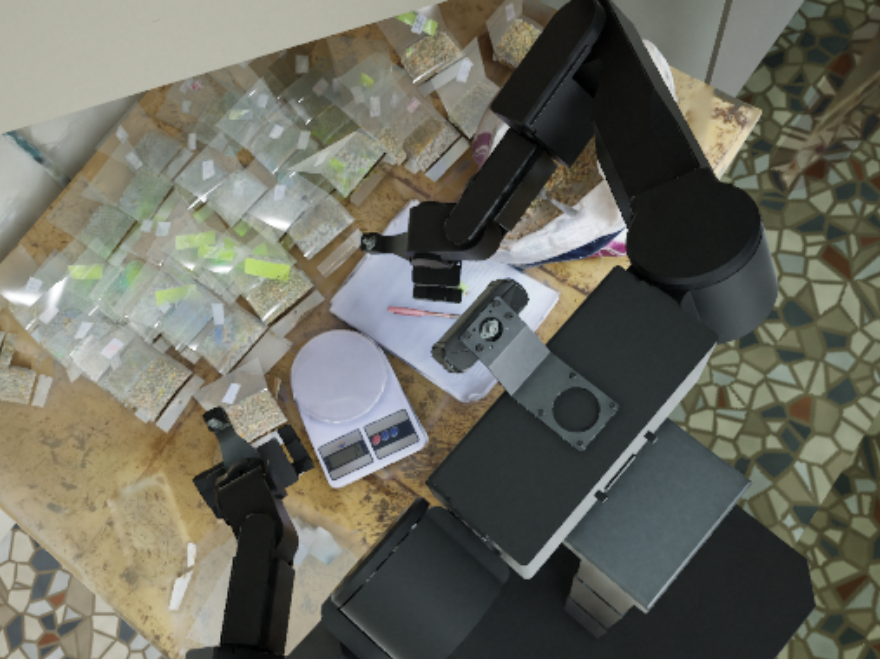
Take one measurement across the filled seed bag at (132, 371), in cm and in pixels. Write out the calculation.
Actual size ≈ 14.0 cm
Edges: (97, 343), (168, 399)
Size in pixels = √((168 - 97)² + (399 - 343)²) = 90 px
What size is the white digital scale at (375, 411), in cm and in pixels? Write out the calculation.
Actual size ≈ 23.1 cm
Edges: (318, 334), (381, 468)
Size in pixels = √((381 - 318)² + (468 - 334)²) = 148 px
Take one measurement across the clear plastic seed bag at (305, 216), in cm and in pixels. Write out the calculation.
Actual size ≈ 12.7 cm
Edges: (270, 189), (333, 237)
Size in pixels = √((333 - 270)² + (237 - 189)²) = 79 px
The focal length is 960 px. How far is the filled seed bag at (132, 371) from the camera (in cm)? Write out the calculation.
Distance from the camera = focal length × actual size / size in pixels = 960 × 14.0 / 90 = 149.3 cm
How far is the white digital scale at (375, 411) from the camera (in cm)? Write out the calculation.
Distance from the camera = focal length × actual size / size in pixels = 960 × 23.1 / 148 = 149.8 cm
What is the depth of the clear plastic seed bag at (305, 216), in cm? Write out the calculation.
Distance from the camera = focal length × actual size / size in pixels = 960 × 12.7 / 79 = 154.3 cm
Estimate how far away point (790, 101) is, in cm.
238.1
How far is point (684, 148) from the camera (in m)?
0.946
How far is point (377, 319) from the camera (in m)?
1.519
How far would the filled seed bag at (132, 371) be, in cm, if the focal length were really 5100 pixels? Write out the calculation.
Distance from the camera = focal length × actual size / size in pixels = 5100 × 14.0 / 90 = 793.3 cm
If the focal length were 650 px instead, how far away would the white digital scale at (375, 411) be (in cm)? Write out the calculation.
Distance from the camera = focal length × actual size / size in pixels = 650 × 23.1 / 148 = 101.5 cm
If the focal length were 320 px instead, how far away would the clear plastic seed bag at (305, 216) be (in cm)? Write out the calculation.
Distance from the camera = focal length × actual size / size in pixels = 320 × 12.7 / 79 = 51.4 cm
